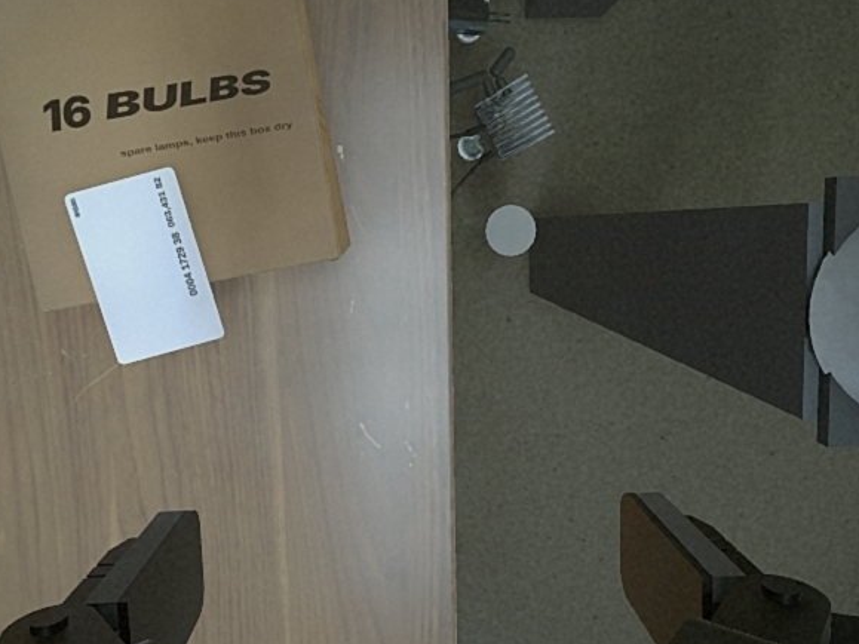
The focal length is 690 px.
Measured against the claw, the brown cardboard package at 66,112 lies left.
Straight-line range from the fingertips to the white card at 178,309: 0.226 m.
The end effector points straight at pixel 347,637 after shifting 0.034 m left and 0.201 m down.
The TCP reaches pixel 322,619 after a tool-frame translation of 0.050 m left, 0.189 m down and 0.288 m forward.
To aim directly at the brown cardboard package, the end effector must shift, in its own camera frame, up.
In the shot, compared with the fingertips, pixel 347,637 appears lower.
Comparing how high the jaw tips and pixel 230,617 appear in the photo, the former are higher.
